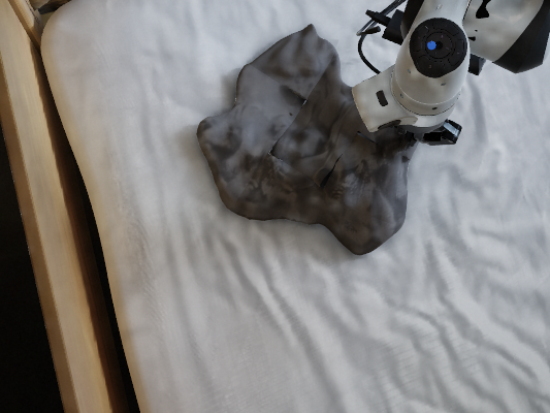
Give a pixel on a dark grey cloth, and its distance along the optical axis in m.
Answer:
(333, 158), 2.488 m

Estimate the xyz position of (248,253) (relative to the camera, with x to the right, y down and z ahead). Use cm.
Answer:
(-3.8, 6.7, 255.8)

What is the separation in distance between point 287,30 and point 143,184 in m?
0.304

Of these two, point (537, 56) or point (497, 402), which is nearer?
point (537, 56)

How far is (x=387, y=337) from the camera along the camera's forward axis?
2.532 m

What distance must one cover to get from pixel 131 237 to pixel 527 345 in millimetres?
580

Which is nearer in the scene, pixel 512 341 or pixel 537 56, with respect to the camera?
pixel 537 56

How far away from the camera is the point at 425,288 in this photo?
99.97 inches

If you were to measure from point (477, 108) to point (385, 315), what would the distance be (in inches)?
12.75

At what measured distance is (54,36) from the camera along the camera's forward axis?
8.639 feet

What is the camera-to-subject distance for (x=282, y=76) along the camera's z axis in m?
2.577

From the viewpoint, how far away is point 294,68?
8.435ft

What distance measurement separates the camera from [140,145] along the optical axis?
2588mm

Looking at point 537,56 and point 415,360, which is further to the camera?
point 415,360

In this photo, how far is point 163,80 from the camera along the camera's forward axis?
260.0cm

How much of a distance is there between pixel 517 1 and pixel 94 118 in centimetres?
70.7

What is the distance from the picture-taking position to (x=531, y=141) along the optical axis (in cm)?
257.0

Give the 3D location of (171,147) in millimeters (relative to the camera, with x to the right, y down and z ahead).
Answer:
(-148, -85, 2587)
